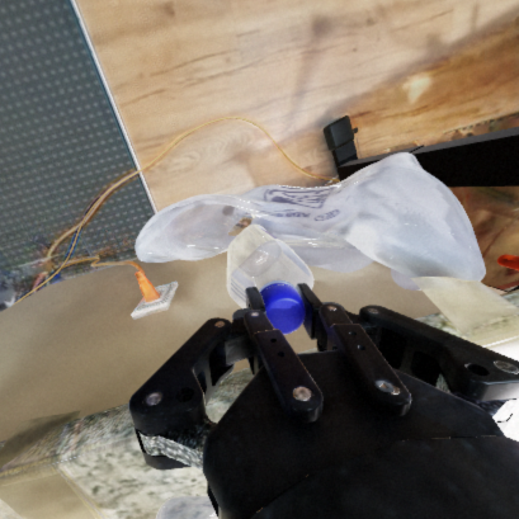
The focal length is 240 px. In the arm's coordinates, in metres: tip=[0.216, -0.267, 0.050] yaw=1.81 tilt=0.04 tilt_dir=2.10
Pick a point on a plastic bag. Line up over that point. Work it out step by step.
Plastic bag: pixel (401, 212)
Going straight down, the gripper lands at: (248, 250)
Error right in the image ≈ 0.150 m
Error up in the image ≈ 0.044 m
Image right, in the arm's axes = (cos(yaw), sin(yaw)) = (cos(1.81), sin(1.81)) = (-0.237, 0.972)
Image up, in the arm's axes = (-sin(yaw), cos(yaw)) = (-0.972, -0.237)
Move = error right × image right + error up × image up = 0.150 × (-0.237, 0.972) + 0.044 × (-0.972, -0.237) = (-0.078, 0.135) m
Goal = tip + move = (0.216, -0.267) + (-0.078, 0.135) = (0.138, -0.132) m
Distance to move = √((-0.078)² + 0.135²) = 0.156 m
Lined up already (within 0.02 m)? 0.156 ≥ 0.02, so no
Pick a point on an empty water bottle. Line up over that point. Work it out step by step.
Empty water bottle: pixel (246, 265)
Going straight down, the gripper lands at: (248, 250)
Error right in the image ≈ -0.018 m
Error up in the image ≈ 0.019 m, after correcting for the viewing angle (in raw pixels, the point is below the landing spot)
Image right, in the arm's axes = (cos(yaw), sin(yaw)) = (cos(1.81), sin(1.81)) = (-0.237, 0.972)
Image up, in the arm's axes = (-sin(yaw), cos(yaw)) = (-0.972, -0.237)
Move = error right × image right + error up × image up = -0.018 × (-0.237, 0.972) + 0.019 × (-0.972, -0.237) = (-0.014, -0.022) m
Goal = tip + move = (0.216, -0.267) + (-0.014, -0.022) = (0.202, -0.289) m
Distance to move = √((-0.014)² + (-0.022)²) = 0.026 m
Lined up already (within 0.02 m)? 0.026 ≥ 0.02, so no
